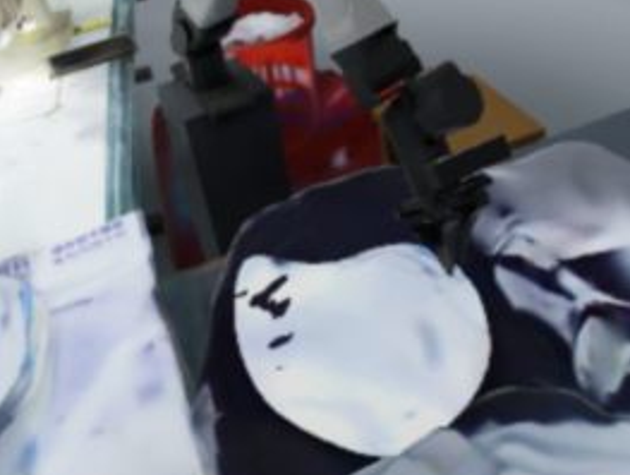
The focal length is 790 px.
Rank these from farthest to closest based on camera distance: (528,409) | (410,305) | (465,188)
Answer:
(410,305) > (465,188) > (528,409)

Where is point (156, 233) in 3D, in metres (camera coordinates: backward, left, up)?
(-2.145, 0.433, 0.009)

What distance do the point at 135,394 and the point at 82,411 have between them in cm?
5.1

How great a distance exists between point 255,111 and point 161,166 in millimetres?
1021

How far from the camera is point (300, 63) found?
193.4 cm

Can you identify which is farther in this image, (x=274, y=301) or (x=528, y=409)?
(x=274, y=301)

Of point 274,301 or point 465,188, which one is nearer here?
point 465,188

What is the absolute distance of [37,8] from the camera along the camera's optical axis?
1478 millimetres

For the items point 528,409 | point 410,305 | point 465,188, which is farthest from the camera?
point 410,305

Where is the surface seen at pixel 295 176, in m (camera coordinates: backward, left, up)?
(-1.991, 0.048, 0.154)

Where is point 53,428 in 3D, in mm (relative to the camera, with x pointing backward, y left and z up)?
(-679, 235, -174)

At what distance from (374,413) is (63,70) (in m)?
0.83

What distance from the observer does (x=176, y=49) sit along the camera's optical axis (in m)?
1.11

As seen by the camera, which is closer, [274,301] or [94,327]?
[94,327]

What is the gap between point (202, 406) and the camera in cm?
86.5

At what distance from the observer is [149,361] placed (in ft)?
2.39

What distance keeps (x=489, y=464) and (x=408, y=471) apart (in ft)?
0.25

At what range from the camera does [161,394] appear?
69.6 cm

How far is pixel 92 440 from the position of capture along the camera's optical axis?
66.3 cm

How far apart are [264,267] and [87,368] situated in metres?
0.32

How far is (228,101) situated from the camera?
1.11m

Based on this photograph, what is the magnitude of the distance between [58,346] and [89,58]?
700mm

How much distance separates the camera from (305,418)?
0.80 metres
